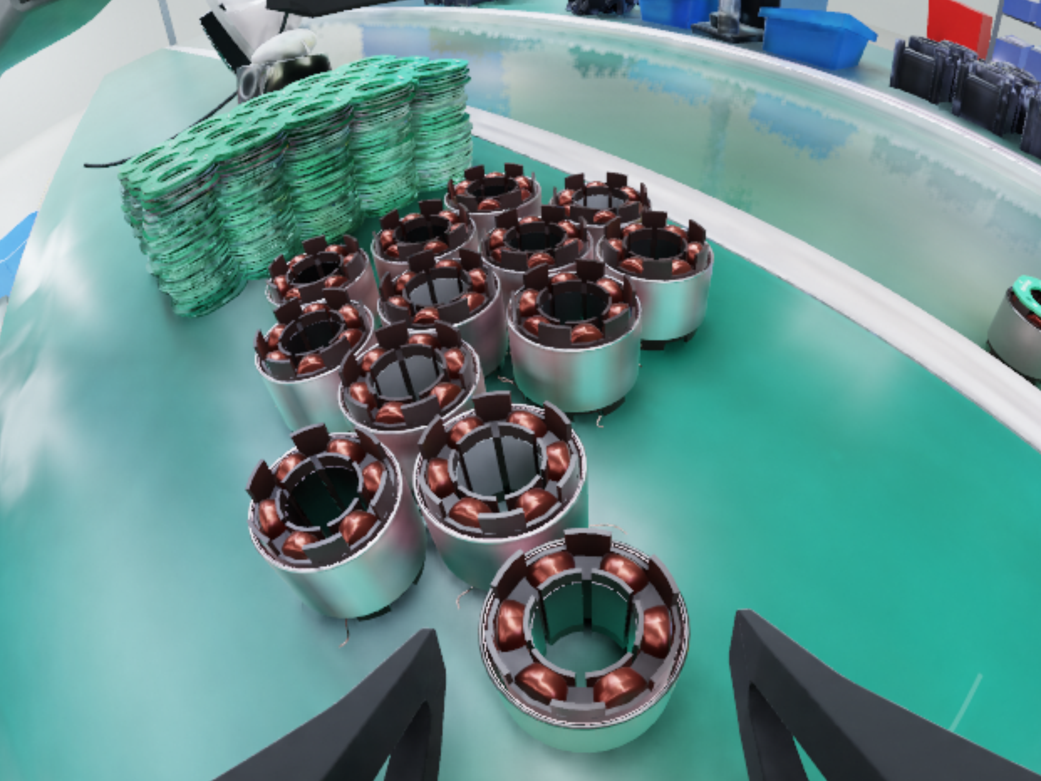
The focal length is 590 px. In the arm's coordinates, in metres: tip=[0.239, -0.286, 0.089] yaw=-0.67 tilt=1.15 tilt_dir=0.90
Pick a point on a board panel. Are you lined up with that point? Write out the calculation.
Board panel: pixel (336, 76)
Where the gripper would land if it went straight down: (587, 699)
Gap right in the picture: about -0.148 m
Gap up in the picture: about 0.340 m
Picture right, in the arm's axes = (cos(yaw), sin(yaw)) = (cos(-0.67), sin(-0.67)) = (0.784, -0.621)
Picture up, in the arm's axes = (-sin(yaw), cos(yaw)) = (0.621, 0.784)
Move = gap right * picture right + gap up * picture up = -0.148 * (0.784, -0.621) + 0.340 * (0.621, 0.784) = (0.095, 0.358) m
Target = tip + move = (0.239, -0.286) + (0.095, 0.358) = (0.334, 0.072) m
Distance to move = sqrt(0.095^2 + 0.358^2) = 0.370 m
Lined up (within 0.02 m)? 0.370 >= 0.02, so no
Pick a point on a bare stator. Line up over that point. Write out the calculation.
Bare stator: pixel (322, 508)
Where the gripper would land if it went straight down: (587, 699)
Gap right in the picture: about -0.076 m
Gap up in the picture: about 0.049 m
Picture right, in the arm's axes = (cos(yaw), sin(yaw)) = (cos(-0.67), sin(-0.67)) = (0.784, -0.621)
Picture up, in the arm's axes = (-sin(yaw), cos(yaw)) = (0.621, 0.784)
Move = gap right * picture right + gap up * picture up = -0.076 * (0.784, -0.621) + 0.049 * (0.621, 0.784) = (-0.029, 0.086) m
Target = tip + move = (0.239, -0.286) + (-0.029, 0.086) = (0.210, -0.200) m
Distance to move = sqrt((-0.029)^2 + 0.086^2) = 0.091 m
Lined up to begin with (within 0.02 m)? 0.091 >= 0.02, so no
